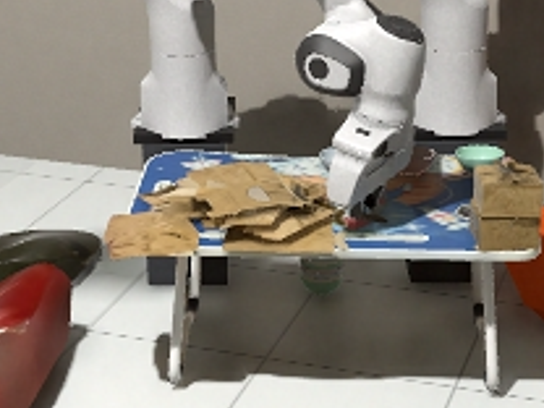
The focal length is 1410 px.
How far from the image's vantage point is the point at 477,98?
2381 mm

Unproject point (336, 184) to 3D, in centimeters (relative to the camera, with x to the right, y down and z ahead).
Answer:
(8.9, -2.7, 196.7)

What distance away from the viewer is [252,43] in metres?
2.819

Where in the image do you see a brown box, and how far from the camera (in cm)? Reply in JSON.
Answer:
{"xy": [487, 228], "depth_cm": 194.9}

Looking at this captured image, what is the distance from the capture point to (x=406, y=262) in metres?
2.549

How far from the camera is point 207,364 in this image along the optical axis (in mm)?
2218

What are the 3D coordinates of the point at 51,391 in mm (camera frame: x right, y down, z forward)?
(-335, 283, 2143)

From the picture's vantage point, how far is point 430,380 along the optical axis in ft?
7.116

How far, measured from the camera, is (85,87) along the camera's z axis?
117.33 inches

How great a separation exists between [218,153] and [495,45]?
637 millimetres

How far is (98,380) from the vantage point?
2.173 meters

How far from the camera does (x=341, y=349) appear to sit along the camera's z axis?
2264mm
